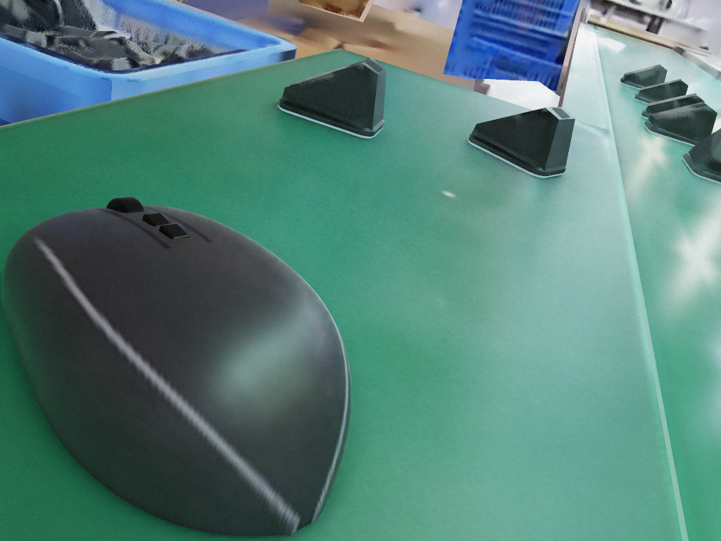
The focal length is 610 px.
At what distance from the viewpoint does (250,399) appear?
0.129 metres

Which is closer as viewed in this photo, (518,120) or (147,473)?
(147,473)

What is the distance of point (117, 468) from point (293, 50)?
85.5 cm

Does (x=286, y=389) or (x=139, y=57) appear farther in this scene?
(x=139, y=57)

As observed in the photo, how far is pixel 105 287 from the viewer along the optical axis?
0.141 m

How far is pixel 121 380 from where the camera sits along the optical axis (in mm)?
129

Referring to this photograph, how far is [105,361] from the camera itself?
13.1cm

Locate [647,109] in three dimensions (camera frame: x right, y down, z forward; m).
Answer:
(0.371, -0.208, 0.788)

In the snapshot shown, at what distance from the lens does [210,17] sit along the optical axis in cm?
94.6

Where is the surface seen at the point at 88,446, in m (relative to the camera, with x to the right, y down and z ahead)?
(-0.060, 0.039, 0.135)

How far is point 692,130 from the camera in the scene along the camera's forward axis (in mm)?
700

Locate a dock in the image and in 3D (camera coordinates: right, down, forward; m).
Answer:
(688, 124), at (0.377, -0.168, 0.699)

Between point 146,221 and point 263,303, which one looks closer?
point 263,303

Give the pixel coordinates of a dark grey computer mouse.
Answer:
(209,398)

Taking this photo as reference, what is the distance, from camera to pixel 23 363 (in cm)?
15.9

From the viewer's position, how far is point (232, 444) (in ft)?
0.415

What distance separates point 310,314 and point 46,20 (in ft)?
3.020

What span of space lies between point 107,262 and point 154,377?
0.037 metres
